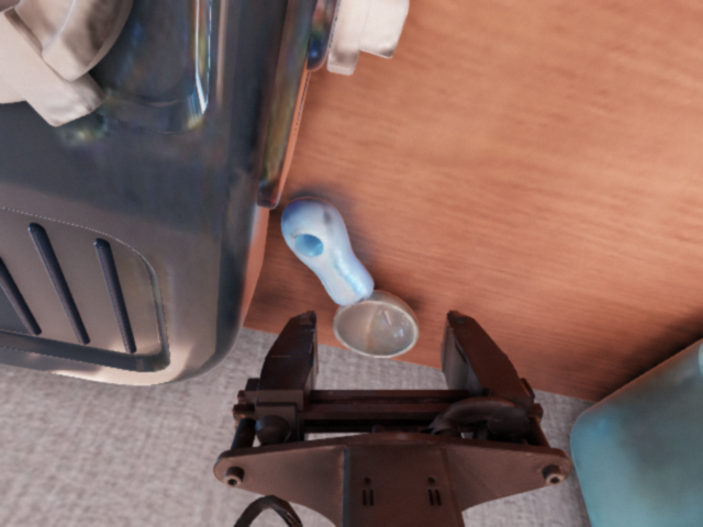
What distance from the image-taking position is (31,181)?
9.1 centimetres

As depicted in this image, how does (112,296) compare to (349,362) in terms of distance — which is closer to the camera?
(112,296)

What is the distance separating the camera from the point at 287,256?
6.67 inches

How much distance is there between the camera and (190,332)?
0.434ft

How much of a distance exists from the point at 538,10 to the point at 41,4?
102 millimetres

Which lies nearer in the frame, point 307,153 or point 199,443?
point 307,153

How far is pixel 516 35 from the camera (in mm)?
104

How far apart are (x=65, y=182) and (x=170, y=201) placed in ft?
0.074

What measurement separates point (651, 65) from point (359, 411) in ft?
0.414

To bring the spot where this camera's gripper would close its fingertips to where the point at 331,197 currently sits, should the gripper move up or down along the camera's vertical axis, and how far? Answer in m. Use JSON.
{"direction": "up", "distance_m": 0.054}

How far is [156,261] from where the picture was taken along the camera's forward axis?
4.25 inches

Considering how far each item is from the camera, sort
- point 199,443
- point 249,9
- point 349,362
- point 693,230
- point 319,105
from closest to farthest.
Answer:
point 249,9
point 319,105
point 693,230
point 199,443
point 349,362

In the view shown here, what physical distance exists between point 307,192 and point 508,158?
67 mm

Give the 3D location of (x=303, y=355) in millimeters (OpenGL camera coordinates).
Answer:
(-16, -32, -142)

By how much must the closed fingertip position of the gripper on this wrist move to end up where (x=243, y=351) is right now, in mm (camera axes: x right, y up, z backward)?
(-68, -15, -36)

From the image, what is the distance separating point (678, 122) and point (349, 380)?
6.78 inches

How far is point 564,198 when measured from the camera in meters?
0.140

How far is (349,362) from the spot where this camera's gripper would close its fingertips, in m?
0.057

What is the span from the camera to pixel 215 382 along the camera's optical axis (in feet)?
0.649

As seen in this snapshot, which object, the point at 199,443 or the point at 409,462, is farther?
the point at 199,443

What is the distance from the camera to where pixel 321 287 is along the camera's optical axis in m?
0.183

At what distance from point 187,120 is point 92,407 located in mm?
153

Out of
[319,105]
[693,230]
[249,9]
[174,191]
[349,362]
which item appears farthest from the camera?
[349,362]

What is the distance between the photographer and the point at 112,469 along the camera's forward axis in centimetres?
16.4

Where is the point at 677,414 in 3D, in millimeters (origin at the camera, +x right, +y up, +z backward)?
(133, -62, -168)

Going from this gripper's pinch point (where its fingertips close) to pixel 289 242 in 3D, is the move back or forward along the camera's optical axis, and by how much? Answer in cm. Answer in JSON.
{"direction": "back", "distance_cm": 3.4}

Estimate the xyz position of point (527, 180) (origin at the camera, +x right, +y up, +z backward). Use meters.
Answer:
(0.058, 0.027, -0.136)
